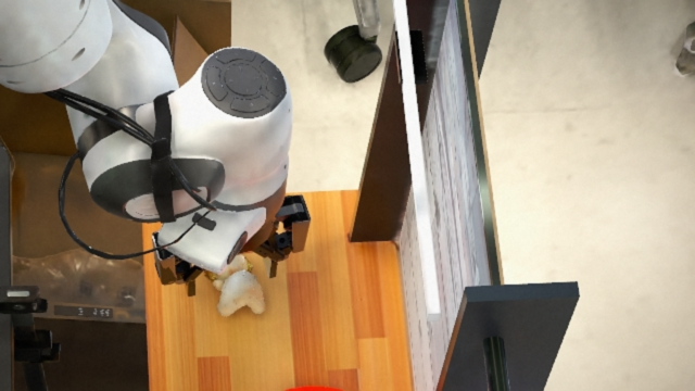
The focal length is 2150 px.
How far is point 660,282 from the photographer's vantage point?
2.747 metres

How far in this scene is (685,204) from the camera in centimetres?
280.7

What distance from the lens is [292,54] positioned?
2.888 meters

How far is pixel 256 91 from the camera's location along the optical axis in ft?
5.660

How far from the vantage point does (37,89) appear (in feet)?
5.129

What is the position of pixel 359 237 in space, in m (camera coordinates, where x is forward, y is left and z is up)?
(2.089, -0.012, -0.041)

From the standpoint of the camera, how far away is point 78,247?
271.6cm

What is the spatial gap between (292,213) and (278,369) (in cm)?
16.7

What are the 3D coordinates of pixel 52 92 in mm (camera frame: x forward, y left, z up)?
(1728, 237, 82)

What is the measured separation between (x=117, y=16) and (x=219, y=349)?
1.356 feet

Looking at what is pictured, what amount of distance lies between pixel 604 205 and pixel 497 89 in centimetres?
21.9

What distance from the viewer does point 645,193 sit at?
2.812 m

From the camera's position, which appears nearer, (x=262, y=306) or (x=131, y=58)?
(x=131, y=58)

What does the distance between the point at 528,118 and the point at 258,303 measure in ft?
2.964

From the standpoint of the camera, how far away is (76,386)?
2529 mm

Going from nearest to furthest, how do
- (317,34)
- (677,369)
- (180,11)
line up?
(180,11)
(677,369)
(317,34)

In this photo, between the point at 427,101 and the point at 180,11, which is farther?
the point at 180,11

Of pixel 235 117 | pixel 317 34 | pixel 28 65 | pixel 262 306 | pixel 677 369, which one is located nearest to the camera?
pixel 28 65

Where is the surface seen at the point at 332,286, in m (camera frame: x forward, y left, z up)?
(2.074, 0.014, -0.087)

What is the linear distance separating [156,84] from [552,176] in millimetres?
1138

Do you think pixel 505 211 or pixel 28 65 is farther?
pixel 505 211

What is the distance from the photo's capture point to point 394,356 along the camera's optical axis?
2041mm

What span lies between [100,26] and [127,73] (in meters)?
0.206
